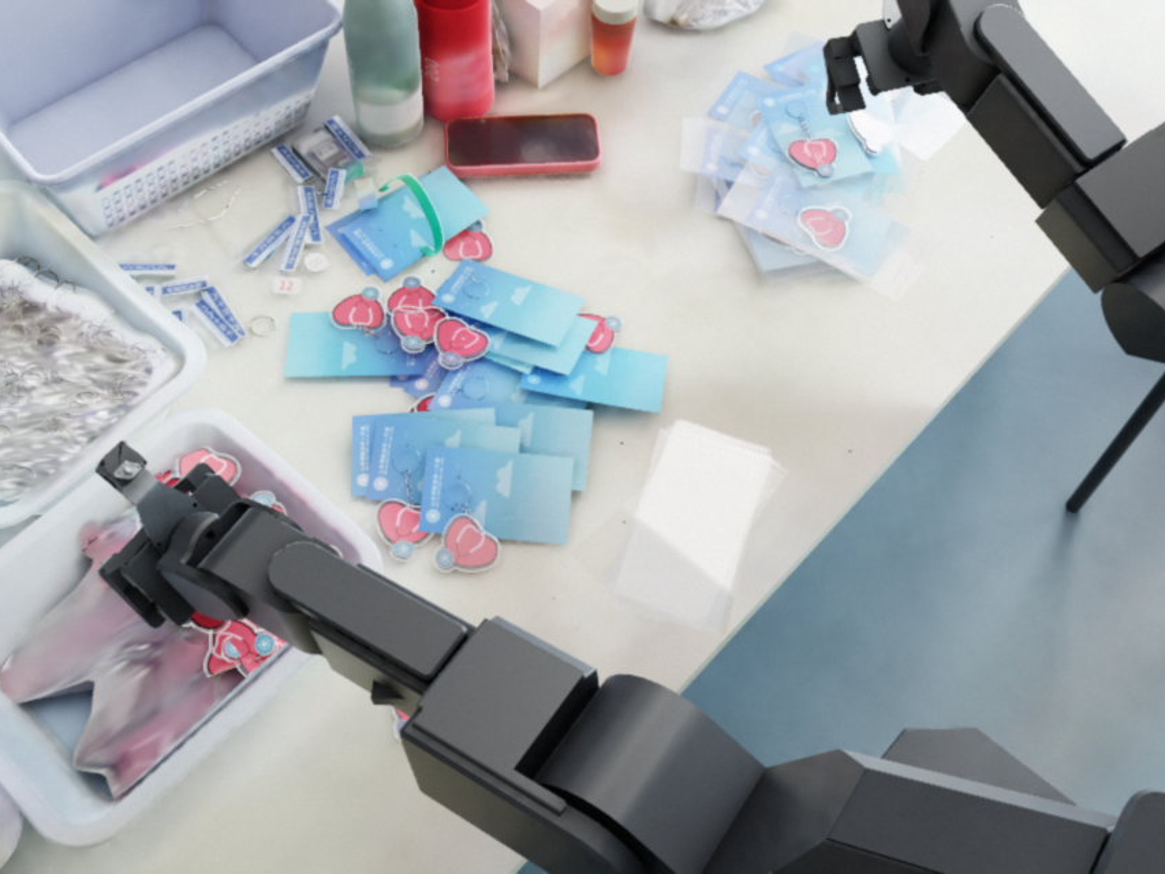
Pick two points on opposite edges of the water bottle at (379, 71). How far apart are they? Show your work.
Actual size ≈ 7.4 cm
Edges: (348, 74), (420, 69)
Apparent size = sqrt((420 - 348)^2 + (74 - 69)^2) = 72 px
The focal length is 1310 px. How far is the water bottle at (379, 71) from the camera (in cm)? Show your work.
Depth = focal length * actual size / apparent size = 1310 * 7.4 / 72 = 134.6 cm
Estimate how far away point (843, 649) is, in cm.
190.4
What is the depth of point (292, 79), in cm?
134.8
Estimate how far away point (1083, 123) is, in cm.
101.3
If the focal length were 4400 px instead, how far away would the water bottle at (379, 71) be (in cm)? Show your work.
Depth = focal length * actual size / apparent size = 4400 * 7.4 / 72 = 452.2 cm
